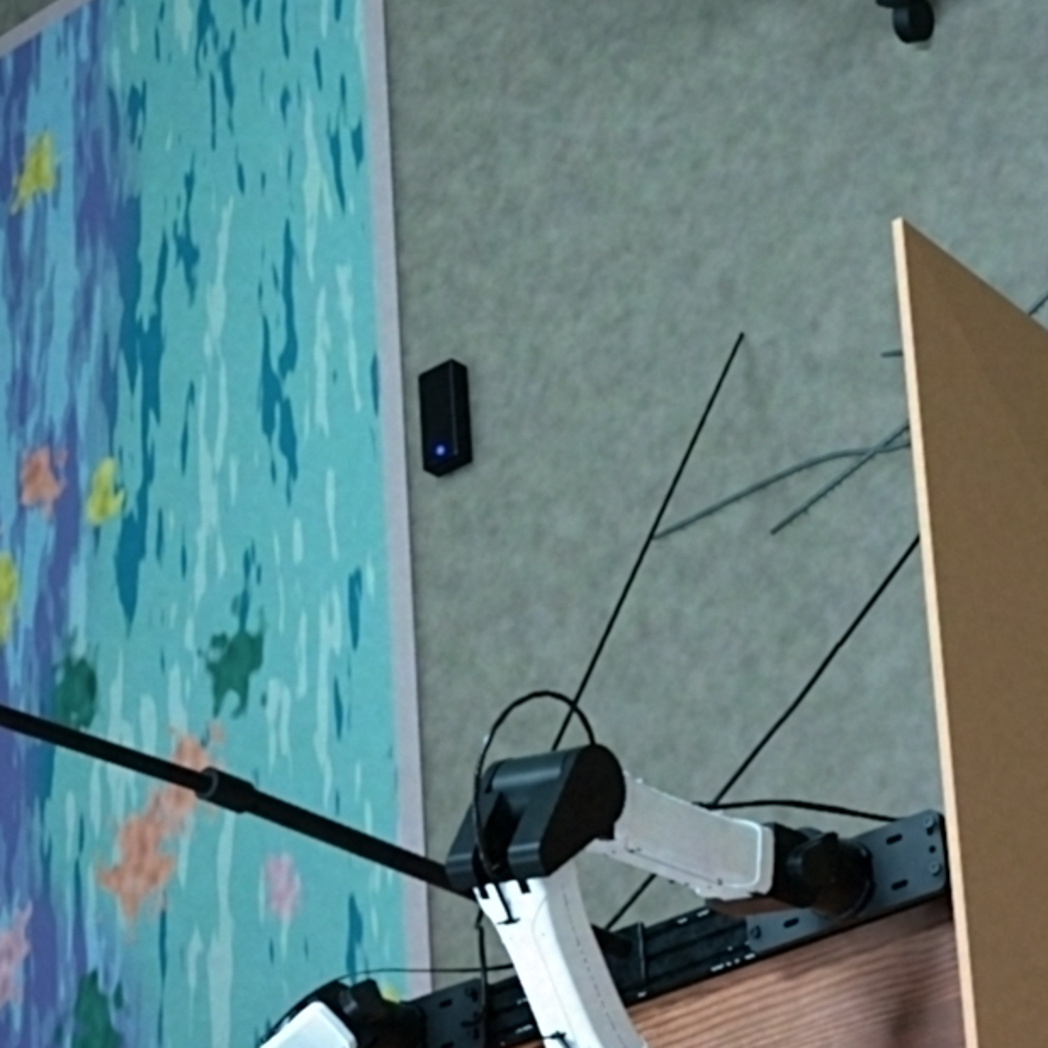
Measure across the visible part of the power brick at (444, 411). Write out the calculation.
Actual size ≈ 15.5 cm
Opposite edges: (441, 361), (448, 473)
Apparent size = √((448 − 441)² + (473 − 361)²) = 112 px
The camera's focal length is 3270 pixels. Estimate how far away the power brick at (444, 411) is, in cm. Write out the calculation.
Depth = focal length × actual size ÷ apparent size = 3270 × 15.5 ÷ 112 = 452.5 cm
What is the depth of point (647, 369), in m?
4.14
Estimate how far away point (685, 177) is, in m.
4.21
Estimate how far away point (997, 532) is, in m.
1.82
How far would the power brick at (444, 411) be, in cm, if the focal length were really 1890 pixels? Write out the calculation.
Depth = focal length × actual size ÷ apparent size = 1890 × 15.5 ÷ 112 = 261.6 cm
